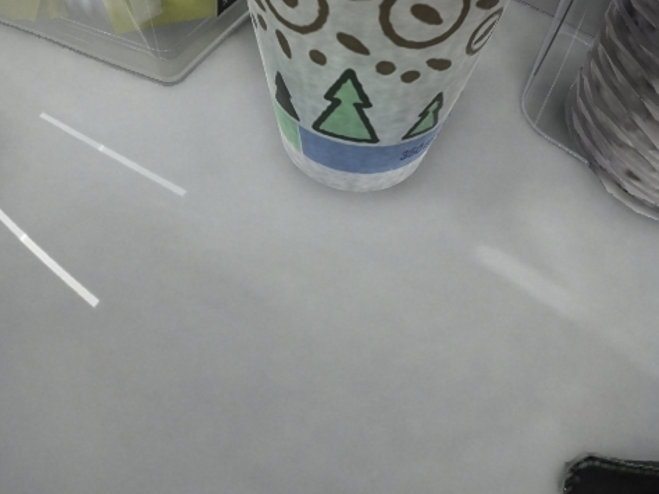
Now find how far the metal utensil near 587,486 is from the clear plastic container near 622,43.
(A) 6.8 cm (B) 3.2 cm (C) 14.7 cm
(C)
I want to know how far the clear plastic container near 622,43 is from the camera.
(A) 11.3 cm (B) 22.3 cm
(A)
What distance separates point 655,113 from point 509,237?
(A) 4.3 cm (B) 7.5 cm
(B)
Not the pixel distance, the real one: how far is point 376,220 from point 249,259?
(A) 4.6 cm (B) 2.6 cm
(A)
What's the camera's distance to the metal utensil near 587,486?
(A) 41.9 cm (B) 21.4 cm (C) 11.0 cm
(C)
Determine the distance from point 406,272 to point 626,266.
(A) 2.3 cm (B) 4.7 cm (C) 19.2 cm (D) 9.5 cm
(D)
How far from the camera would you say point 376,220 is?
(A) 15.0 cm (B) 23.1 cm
(A)
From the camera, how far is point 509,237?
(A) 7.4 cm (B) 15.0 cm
(B)
